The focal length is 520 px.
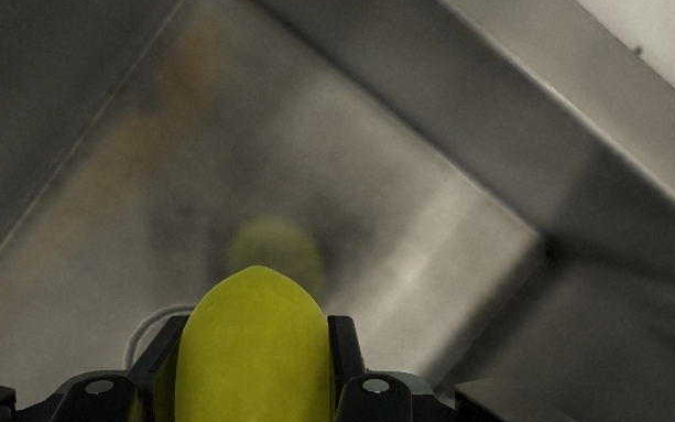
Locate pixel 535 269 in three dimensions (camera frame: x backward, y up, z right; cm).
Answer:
(-16.7, -1.8, 6.2)

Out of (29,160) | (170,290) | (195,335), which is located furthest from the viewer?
(170,290)

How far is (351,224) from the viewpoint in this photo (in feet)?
0.530

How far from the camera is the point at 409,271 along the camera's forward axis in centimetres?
16.5

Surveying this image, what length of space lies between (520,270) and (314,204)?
68 mm

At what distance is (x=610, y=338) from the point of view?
0.134 meters

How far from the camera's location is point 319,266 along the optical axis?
0.163 meters

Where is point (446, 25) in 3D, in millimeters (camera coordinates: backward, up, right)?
(-92, 33, 19)

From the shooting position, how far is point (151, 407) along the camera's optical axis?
3.79 inches

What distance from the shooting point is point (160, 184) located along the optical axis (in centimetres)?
15.5

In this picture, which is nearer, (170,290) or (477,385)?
(477,385)

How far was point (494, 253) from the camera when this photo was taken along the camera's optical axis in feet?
0.544

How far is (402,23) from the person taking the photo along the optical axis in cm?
10.3

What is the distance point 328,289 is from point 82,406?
3.60 inches

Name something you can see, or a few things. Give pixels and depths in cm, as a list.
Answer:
- yellow lemon (264, 348): 10.7 cm

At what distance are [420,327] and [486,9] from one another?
10.7 centimetres

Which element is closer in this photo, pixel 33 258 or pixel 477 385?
pixel 477 385

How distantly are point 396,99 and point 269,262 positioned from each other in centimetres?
6.3
